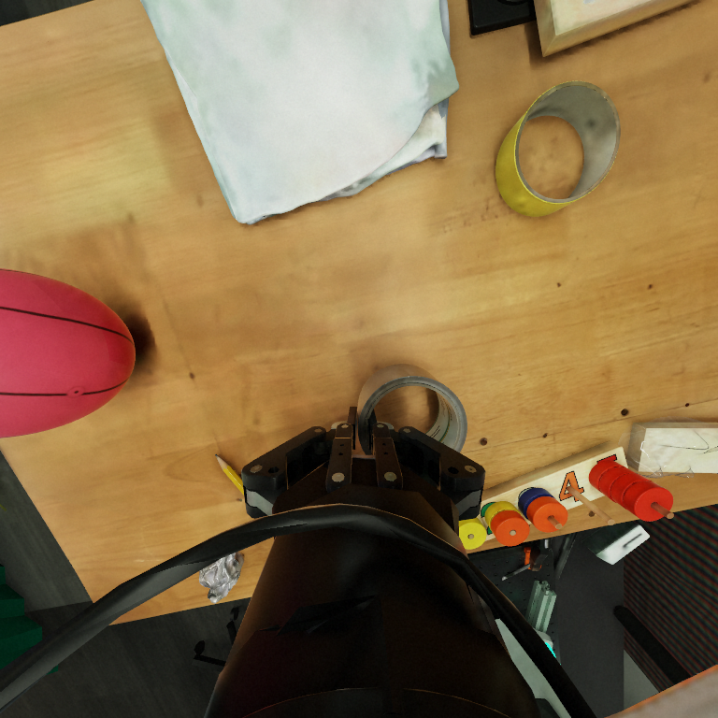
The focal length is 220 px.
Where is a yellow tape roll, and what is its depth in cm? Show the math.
Location: (585, 97)
Edge pixels: (520, 118), (599, 184)
Span in pixels = √((599 − 520)² + (184 − 118)²) = 103 px
True span ≈ 8.2 cm
Distance from the camera = focal length × true span ÷ span in pixels = 220 × 8.2 ÷ 103 = 17.5 cm
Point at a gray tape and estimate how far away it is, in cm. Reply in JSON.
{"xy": [382, 380], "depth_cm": 18.6}
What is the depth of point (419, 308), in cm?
22.3
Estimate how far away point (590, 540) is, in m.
0.430
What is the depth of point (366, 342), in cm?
22.9
